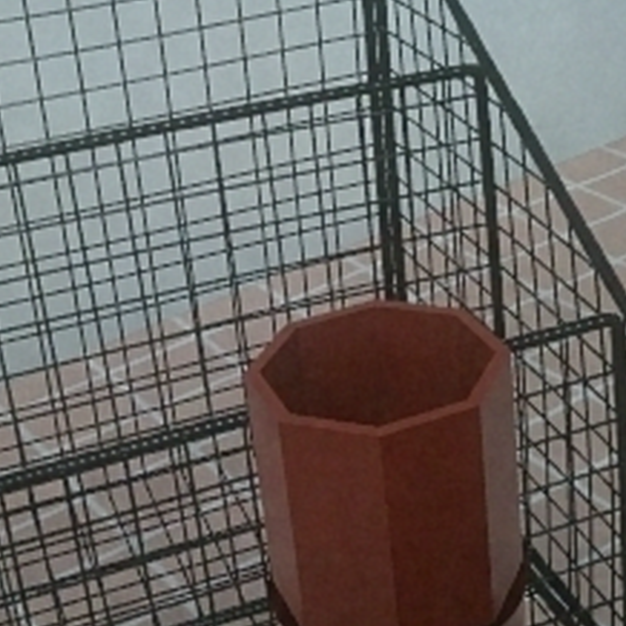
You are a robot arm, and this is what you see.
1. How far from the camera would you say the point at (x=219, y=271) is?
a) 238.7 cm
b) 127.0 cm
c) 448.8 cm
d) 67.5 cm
d
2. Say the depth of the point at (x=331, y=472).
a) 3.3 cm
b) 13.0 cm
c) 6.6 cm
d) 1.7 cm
b
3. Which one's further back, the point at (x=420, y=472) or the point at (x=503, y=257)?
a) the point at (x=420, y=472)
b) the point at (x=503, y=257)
b
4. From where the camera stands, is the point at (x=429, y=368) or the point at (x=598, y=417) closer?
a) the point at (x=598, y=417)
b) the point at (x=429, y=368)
b
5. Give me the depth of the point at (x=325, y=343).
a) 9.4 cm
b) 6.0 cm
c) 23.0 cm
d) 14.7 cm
d
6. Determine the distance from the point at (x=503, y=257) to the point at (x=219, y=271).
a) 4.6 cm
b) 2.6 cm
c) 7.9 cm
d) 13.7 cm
d
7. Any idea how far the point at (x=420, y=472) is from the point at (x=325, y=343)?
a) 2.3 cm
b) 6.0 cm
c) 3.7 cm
a
